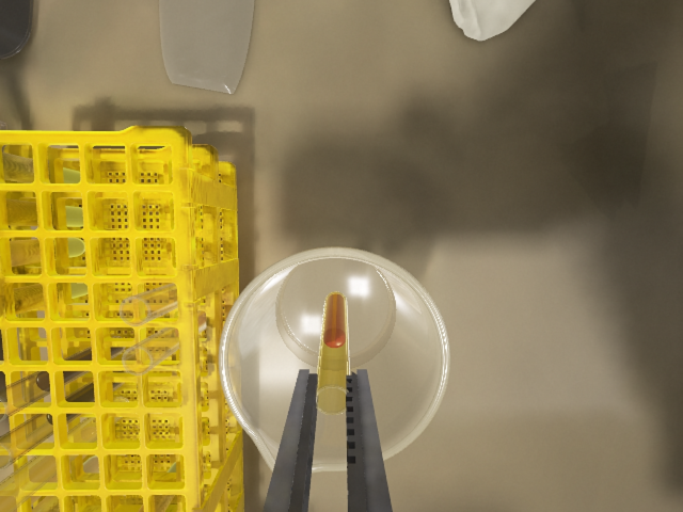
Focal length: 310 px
how far apart the clear tube at (142, 310) and the point at (370, 8)
[m] 0.213
how far apart the point at (425, 54) and the point at (571, 38)
[m] 0.092
how far apart the point at (81, 405) and the point at (581, 272)
[m] 0.293
how far apart the point at (463, 411) and the point at (462, 169)
[m] 0.163
